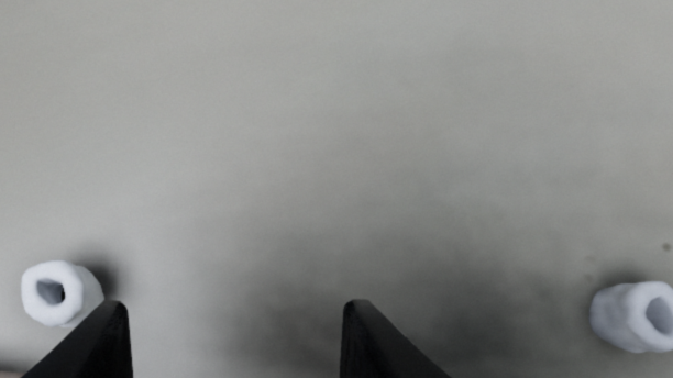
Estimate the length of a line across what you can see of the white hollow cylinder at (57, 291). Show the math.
True size ≈ 2.1 cm
Opposite edges: (32, 317), (82, 267)
Size in the image = √((82 − 32)² + (317 − 267)²) = 71 px
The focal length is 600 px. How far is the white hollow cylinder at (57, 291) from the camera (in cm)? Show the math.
Depth = focal length × true size ÷ size in the image = 600 × 2.1 ÷ 71 = 17.7 cm
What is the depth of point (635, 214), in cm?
19.3
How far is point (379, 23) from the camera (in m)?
0.21
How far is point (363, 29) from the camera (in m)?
0.21
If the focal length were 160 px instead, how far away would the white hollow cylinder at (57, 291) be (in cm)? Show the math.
Depth = focal length × true size ÷ size in the image = 160 × 2.1 ÷ 71 = 4.7 cm
